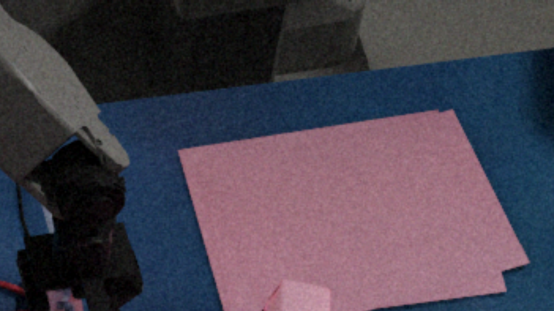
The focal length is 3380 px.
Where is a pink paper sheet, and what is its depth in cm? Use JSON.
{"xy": [379, 215], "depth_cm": 361.8}
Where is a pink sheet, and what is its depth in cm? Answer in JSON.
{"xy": [247, 302], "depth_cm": 354.8}
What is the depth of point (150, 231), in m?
3.584
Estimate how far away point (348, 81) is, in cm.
370.8
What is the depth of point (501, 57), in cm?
374.6
